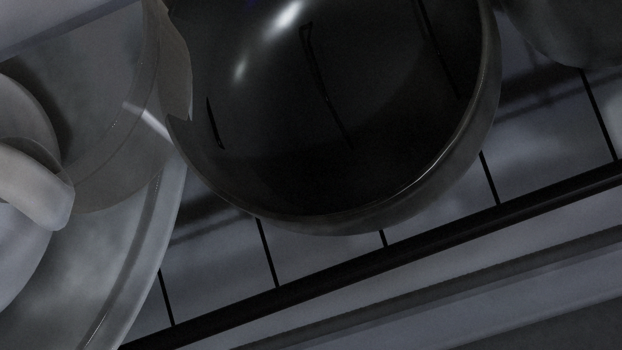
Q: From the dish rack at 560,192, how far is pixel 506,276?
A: 78 millimetres
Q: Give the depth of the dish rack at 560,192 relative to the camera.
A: 375 millimetres
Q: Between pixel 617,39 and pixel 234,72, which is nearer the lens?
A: pixel 617,39
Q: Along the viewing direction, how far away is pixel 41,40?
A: 224 millimetres
